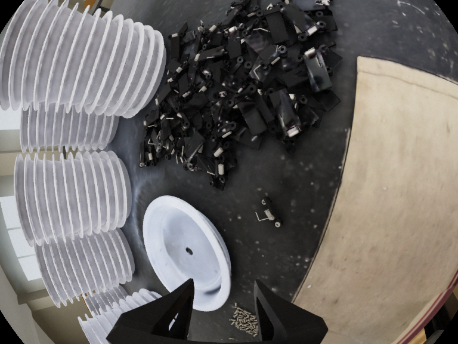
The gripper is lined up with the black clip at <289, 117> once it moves 5.5 centimetres to the right and 13.2 centimetres up.
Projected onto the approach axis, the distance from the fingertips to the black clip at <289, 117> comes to 3.4 centimetres.
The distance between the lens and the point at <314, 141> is 15.0 centimetres.
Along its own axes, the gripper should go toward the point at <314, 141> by 8.0 centimetres to the right and 11.3 centimetres up.
